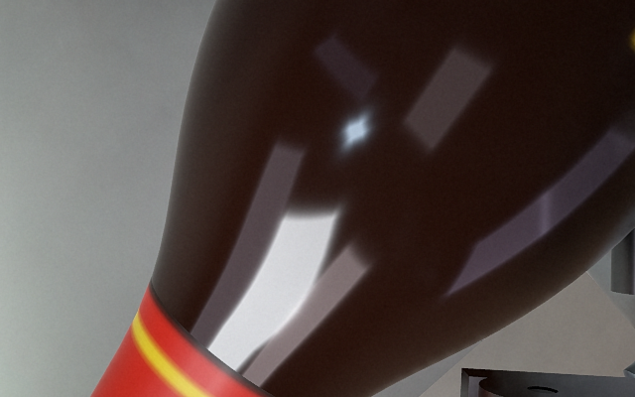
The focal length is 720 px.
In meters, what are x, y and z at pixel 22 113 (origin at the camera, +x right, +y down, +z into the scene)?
(-0.229, -0.066, 0.556)

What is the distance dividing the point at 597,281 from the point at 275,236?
0.408 meters

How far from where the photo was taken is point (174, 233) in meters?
0.097

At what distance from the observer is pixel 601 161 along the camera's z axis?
3.12 inches

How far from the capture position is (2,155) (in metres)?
0.565

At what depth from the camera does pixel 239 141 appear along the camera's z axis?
85mm

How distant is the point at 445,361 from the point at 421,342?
77.3 cm

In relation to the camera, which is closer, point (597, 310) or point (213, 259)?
point (213, 259)

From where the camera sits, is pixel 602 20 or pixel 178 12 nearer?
pixel 602 20

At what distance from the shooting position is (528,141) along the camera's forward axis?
7.6cm

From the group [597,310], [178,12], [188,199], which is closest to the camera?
[188,199]

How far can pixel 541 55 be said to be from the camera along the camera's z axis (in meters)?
0.074

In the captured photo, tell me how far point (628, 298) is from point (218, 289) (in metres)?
0.368

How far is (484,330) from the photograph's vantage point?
94 mm

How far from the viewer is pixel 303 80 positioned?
8.0 cm

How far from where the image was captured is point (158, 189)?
621mm

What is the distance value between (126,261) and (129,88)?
0.159 metres

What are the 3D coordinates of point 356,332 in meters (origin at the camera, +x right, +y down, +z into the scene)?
(0.005, 0.016, 0.088)

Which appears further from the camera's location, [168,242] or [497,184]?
[168,242]

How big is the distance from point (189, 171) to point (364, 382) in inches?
1.43

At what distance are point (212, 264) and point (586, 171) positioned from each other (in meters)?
0.046

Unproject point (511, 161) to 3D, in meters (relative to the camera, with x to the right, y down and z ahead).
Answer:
(0.021, -0.004, 0.077)

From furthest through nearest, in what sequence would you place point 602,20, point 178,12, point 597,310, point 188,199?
1. point 597,310
2. point 178,12
3. point 188,199
4. point 602,20
